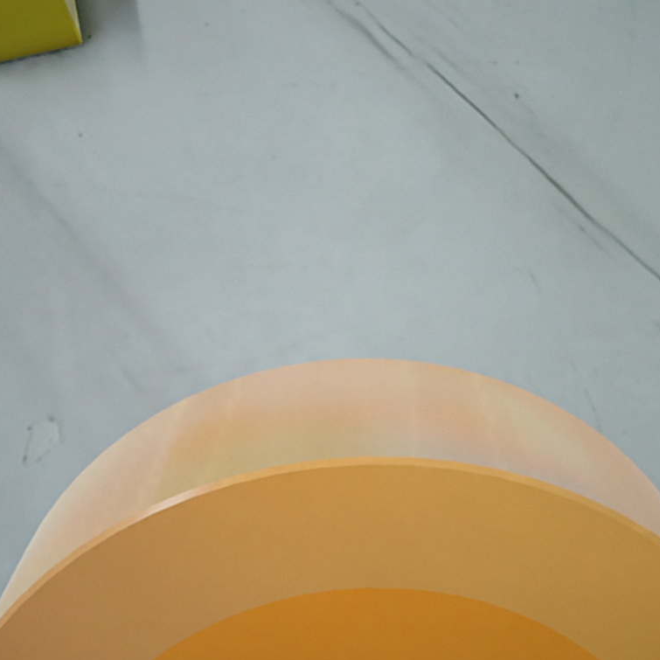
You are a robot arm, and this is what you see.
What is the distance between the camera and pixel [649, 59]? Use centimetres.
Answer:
26.7 centimeters.
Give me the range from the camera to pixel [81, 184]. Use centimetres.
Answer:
26.2 centimeters.
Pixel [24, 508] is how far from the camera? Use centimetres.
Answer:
23.3 centimeters.
